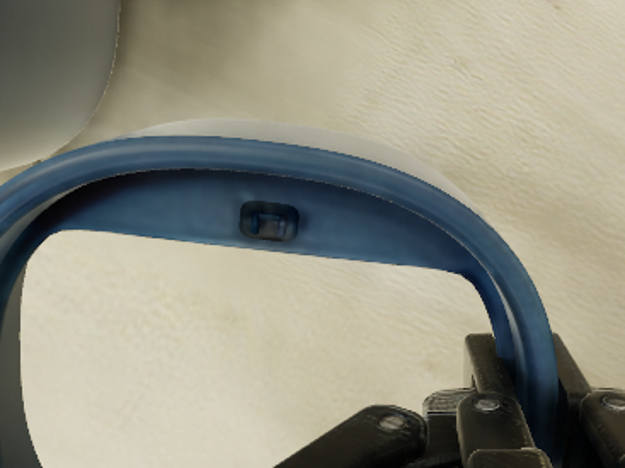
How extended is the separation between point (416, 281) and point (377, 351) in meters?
0.034

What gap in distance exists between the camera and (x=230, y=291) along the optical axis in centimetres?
27.2

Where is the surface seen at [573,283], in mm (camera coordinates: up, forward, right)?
(-20, 262, 106)

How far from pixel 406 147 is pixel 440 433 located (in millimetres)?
151

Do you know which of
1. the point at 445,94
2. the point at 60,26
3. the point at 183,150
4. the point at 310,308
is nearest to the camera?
the point at 183,150

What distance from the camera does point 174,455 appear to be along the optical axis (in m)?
0.289

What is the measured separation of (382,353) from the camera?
0.274 meters

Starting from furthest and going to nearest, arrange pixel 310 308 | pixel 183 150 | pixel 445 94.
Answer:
1. pixel 310 308
2. pixel 445 94
3. pixel 183 150

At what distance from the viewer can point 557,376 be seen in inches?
5.26

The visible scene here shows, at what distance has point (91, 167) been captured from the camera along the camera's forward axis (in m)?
0.129

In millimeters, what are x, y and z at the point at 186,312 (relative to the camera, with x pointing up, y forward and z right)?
(-32, 275, -50)

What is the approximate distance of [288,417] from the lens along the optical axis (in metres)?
0.282

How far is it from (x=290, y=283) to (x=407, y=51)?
0.100 m

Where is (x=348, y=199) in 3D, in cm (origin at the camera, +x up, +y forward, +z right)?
(0.7, 14.1, 0.8)

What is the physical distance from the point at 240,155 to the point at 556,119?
16.5cm

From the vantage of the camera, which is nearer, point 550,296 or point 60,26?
point 60,26

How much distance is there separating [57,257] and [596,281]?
215 millimetres

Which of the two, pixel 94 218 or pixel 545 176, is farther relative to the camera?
pixel 545 176

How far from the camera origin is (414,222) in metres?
0.141

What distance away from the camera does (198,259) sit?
0.270 m

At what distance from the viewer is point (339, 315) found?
271mm

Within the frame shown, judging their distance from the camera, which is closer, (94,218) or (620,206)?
(94,218)

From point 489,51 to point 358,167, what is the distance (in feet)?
0.473
